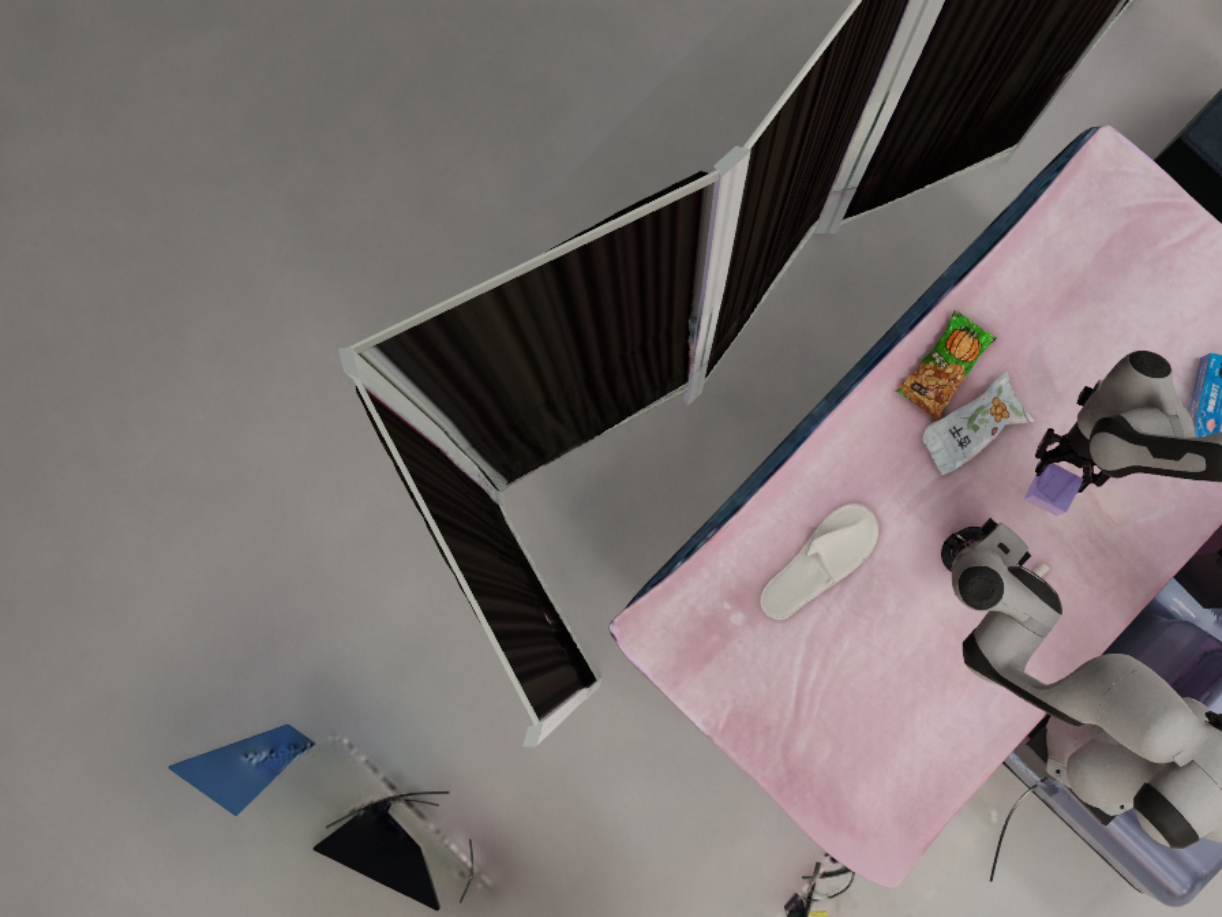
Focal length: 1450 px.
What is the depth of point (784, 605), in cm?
275.2
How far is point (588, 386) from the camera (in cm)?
274.2
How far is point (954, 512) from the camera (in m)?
2.763
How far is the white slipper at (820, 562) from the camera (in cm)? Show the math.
True size: about 27.8 cm
Endpoints: (769, 615), (872, 511)
Size in pixels = sqrt((872 - 769)^2 + (615 - 511)^2) = 146 px
Depth = focal length * true size / size in pixels = 1450 * 27.8 / 146 = 276.1 cm
